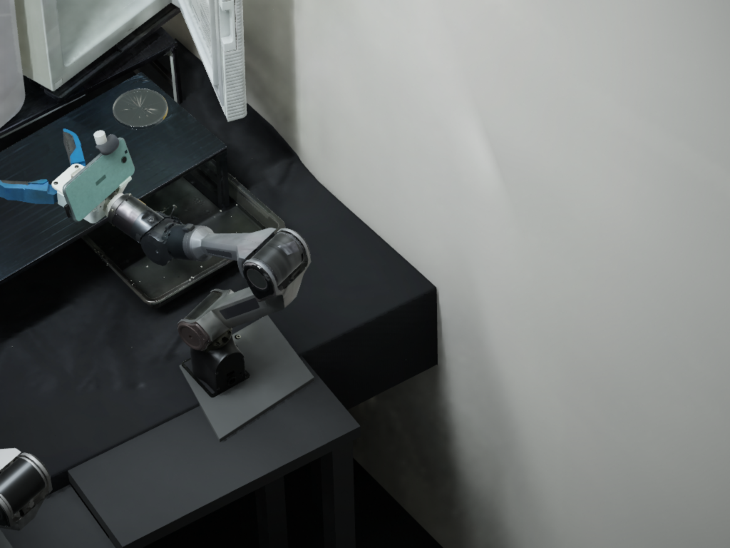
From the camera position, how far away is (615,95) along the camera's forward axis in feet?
11.931

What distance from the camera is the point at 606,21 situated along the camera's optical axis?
140.33 inches

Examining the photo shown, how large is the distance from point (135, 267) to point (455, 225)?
0.590 metres

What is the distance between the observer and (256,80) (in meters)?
4.603

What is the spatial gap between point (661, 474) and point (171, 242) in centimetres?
86.9

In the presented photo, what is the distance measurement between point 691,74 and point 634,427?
31.31 inches

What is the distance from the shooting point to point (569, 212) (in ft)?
12.808

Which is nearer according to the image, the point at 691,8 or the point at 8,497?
the point at 691,8

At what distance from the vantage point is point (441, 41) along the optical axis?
3.976m

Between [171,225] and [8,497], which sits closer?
[8,497]

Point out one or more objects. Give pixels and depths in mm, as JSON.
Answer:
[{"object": "petri dish", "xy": [147, 106], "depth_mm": 4482}]

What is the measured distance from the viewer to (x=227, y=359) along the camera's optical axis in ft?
13.732

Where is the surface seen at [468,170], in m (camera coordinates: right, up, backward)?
(0.167, 0.167, -4.107)

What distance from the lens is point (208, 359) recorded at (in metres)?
4.190

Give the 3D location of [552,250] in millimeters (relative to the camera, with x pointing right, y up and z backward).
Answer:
(297, 38, -4001)

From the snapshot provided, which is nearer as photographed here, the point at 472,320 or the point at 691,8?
the point at 691,8

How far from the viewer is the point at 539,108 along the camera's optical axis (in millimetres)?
3829

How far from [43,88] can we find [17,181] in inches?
14.02
